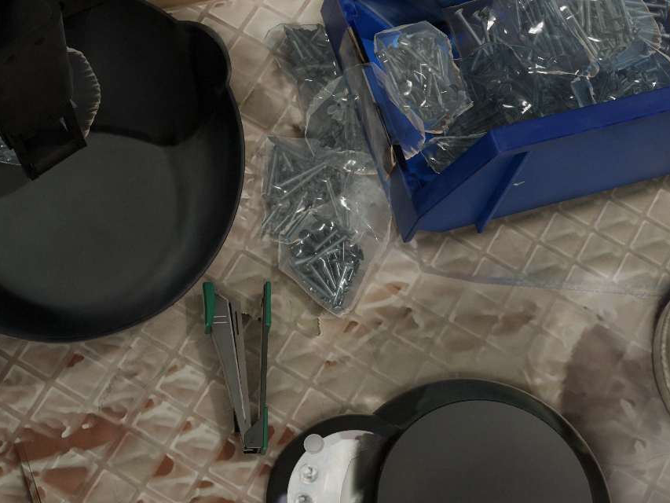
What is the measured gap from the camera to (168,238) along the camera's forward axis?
799 millimetres

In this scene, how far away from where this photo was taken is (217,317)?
2.543 feet

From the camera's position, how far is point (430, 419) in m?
0.740

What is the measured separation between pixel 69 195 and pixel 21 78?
0.221 meters

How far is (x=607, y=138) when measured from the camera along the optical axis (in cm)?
76.3

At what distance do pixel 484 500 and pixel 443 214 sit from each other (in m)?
0.166

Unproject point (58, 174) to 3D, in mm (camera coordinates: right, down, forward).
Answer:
(-159, -45, 805)

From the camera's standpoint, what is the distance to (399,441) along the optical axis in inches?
28.90

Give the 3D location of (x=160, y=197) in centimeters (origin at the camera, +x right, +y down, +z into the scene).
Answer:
(-10.0, -3.1, 80.7)

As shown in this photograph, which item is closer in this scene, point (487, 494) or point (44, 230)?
point (487, 494)

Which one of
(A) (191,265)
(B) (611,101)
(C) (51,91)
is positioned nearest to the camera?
(C) (51,91)

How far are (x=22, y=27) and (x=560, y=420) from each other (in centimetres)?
37.5

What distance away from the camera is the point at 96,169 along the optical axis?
0.808 m

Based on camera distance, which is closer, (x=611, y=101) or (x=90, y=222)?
(x=611, y=101)

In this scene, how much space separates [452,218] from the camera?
81.0 cm

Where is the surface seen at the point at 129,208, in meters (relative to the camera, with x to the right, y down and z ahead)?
(-0.117, -0.025, 0.802)

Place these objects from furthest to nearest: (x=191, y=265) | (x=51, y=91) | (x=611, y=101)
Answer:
(x=191, y=265) → (x=611, y=101) → (x=51, y=91)

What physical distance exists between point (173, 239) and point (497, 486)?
229 mm

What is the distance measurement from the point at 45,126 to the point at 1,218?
0.108 meters

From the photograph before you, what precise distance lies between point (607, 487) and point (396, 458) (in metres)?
0.125

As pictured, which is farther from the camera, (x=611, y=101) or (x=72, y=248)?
(x=72, y=248)

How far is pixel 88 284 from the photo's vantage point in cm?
78.3

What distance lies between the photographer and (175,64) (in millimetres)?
796
